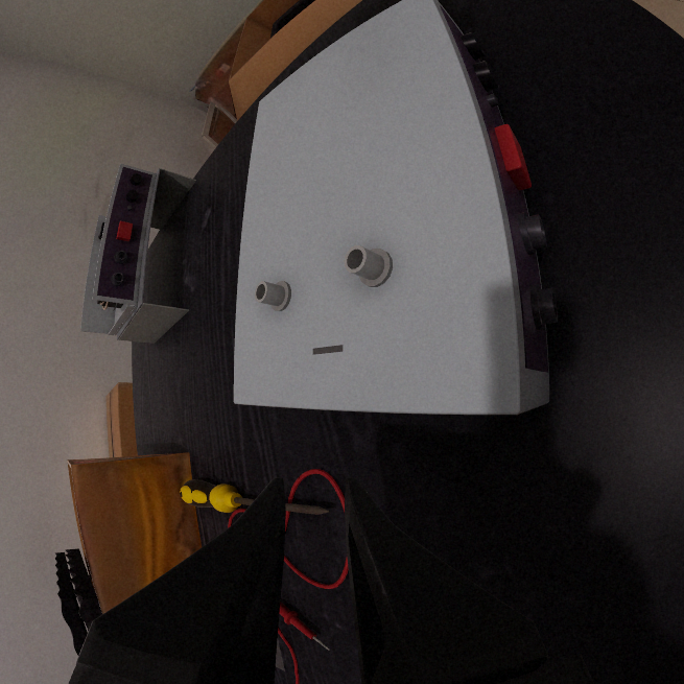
- Estimate how far from the lens the point at (255, 27) is. Answer in a sentence.
- The point at (255, 27) is at a depth of 0.500 m.
- Depth of the yellow screwdriver at (190, 495) from the viewer? Answer in a sentence.
- The yellow screwdriver at (190, 495) is at a depth of 0.292 m.
- Give the depth of the metal enclosure at (169, 187) relative to the camera. Answer in a sentence.
- The depth of the metal enclosure at (169, 187) is 0.429 m.
- What's the spatial distance between the point at (619, 609) and the yellow screwdriver at (190, 495)? Answer in a sentence.
- The actual distance between the point at (619, 609) and the yellow screwdriver at (190, 495) is close to 0.343 m.
- In this picture, how far from the camera is the point at (619, 609)? Answer in a sentence.
- From the viewpoint of this photo, the point at (619, 609) is 0.083 m away.
